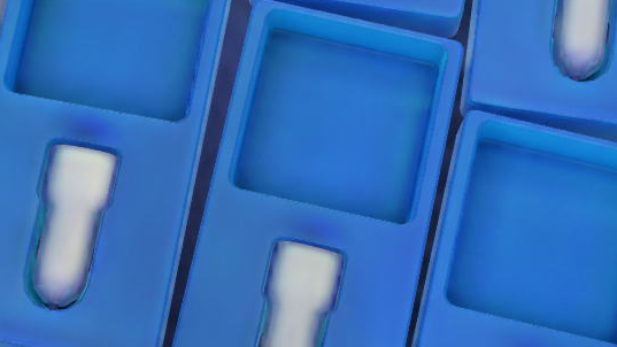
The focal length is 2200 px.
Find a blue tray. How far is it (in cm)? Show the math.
Pixel: (305, 115)
Opposite edges: (213, 171), (430, 218)
Size in the image = sqrt((430 - 213)^2 + (218 - 171)^2) = 222 px
Actual size: about 7.9 cm
Distance = focal length * actual size / size in the image = 2200 * 7.9 / 222 = 78.3 cm
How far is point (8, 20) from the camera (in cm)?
80.3
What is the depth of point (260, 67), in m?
0.821
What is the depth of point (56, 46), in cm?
82.2
